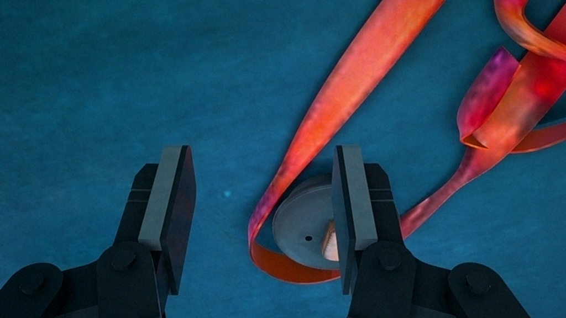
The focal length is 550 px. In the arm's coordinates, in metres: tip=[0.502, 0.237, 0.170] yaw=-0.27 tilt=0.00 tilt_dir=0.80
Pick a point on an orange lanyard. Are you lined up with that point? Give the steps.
Orange lanyard: pixel (522, 90)
Where the gripper would land: (267, 42)
Error right in the image ≈ 0.105 m
Error up in the image ≈ -0.019 m
Image right, in the arm's axes = (cos(yaw), sin(yaw)) = (cos(-0.27), sin(-0.27)) = (0.964, -0.267)
Image up, in the arm's axes = (-sin(yaw), cos(yaw)) = (0.267, 0.964)
Move = error right × image right + error up × image up = 0.105 × (0.964, -0.267) + (-0.019) × (0.267, 0.964) = (0.096, -0.046) m
Target = tip + move = (0.502, 0.237) + (0.096, -0.046) = (0.598, 0.191) m
Length of the move = √(0.096² + (-0.046)²) = 0.106 m
Lined up (within 0.02 m)? 0.106 ≥ 0.02, so no
